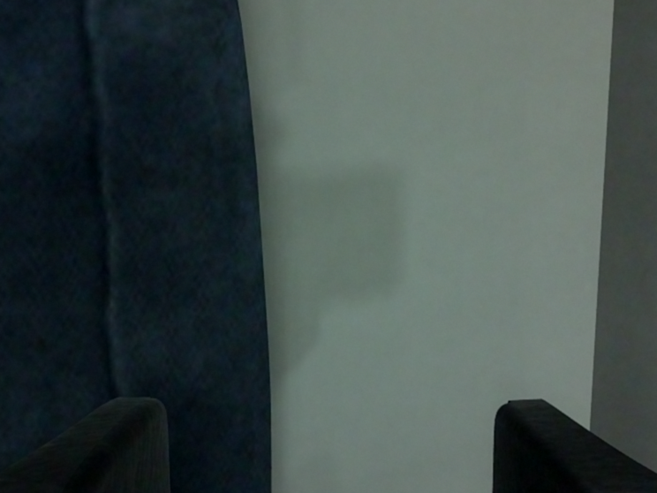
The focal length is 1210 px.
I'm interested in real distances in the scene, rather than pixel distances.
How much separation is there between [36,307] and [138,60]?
3.2 cm

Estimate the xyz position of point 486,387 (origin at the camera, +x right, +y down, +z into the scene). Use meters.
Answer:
(0.029, 0.026, 0.221)

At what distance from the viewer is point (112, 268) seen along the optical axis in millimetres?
150

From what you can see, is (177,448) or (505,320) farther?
(505,320)

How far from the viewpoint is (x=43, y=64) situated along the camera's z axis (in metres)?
0.137

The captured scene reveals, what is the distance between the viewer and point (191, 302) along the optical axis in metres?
0.158

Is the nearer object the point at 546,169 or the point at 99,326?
the point at 99,326

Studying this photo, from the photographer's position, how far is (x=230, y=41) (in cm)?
14.9

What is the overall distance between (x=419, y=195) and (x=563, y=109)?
0.107 feet

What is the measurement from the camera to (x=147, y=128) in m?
0.148

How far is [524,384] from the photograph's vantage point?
226mm

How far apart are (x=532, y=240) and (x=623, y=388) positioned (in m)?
0.114

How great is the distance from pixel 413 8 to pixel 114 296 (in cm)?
6.9

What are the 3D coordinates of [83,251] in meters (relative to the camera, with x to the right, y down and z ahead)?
(-0.030, 0.001, 0.147)

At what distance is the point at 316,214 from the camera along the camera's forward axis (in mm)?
189

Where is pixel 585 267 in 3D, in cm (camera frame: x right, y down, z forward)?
(4.8, 0.4, 22.6)

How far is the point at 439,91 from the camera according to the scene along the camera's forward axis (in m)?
0.195

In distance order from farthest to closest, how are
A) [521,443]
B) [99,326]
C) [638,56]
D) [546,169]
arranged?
[638,56], [546,169], [99,326], [521,443]

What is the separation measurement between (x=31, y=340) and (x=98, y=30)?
38 mm

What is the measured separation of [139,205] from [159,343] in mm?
19

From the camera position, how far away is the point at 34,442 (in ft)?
0.486

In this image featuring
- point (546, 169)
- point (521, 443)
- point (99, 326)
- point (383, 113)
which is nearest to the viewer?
point (521, 443)

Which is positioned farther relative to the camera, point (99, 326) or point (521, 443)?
point (99, 326)
